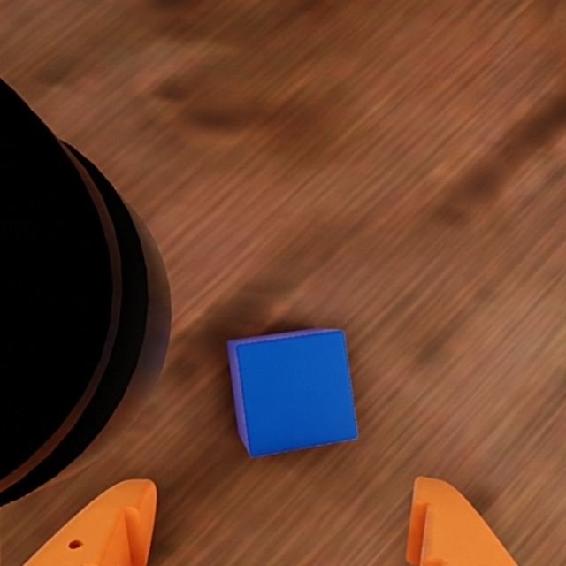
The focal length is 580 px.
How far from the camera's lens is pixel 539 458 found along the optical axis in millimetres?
127

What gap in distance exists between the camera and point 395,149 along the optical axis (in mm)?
126

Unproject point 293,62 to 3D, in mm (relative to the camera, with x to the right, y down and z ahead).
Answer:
(2, -47, 123)

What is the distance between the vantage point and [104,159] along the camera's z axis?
11.4cm

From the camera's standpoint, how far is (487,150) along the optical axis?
0.425 ft

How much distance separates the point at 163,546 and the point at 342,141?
0.09 m

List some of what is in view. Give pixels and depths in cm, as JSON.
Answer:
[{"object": "blue cube", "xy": [273, 415], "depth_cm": 9.8}]

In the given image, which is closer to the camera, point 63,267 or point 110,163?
point 63,267

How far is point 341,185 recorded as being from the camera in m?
0.12

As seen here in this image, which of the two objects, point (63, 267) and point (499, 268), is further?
point (499, 268)

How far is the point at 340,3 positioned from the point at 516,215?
0.06 meters

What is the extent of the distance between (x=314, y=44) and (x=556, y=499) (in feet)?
0.37

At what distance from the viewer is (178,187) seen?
0.12 m

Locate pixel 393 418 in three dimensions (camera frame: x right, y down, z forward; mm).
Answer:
(23, 29, 122)

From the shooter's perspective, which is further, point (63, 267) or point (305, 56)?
point (305, 56)

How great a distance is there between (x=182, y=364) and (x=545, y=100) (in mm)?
101

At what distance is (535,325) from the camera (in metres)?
0.13

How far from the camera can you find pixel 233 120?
120mm
